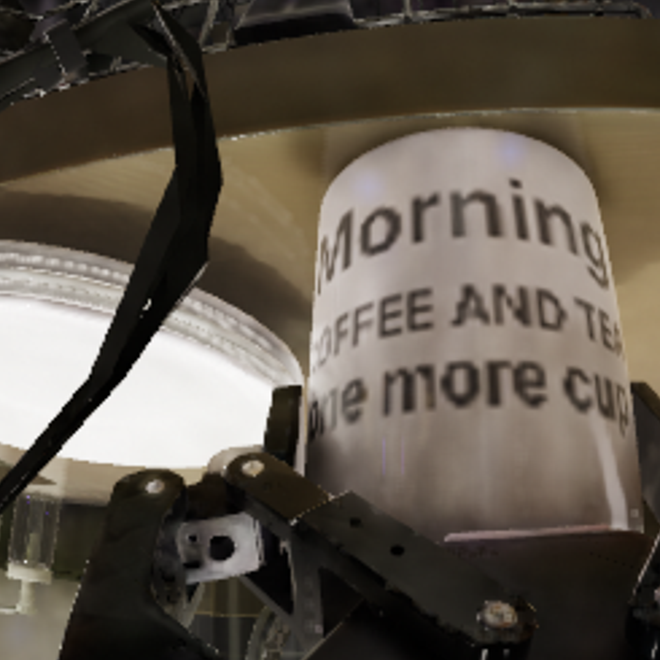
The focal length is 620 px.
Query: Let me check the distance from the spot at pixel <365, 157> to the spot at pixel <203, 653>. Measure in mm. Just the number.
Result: 121
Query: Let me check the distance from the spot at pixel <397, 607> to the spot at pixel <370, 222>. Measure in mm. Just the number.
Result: 90
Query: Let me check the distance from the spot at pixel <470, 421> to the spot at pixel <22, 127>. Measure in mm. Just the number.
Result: 166
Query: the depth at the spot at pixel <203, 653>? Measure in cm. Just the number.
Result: 7.1
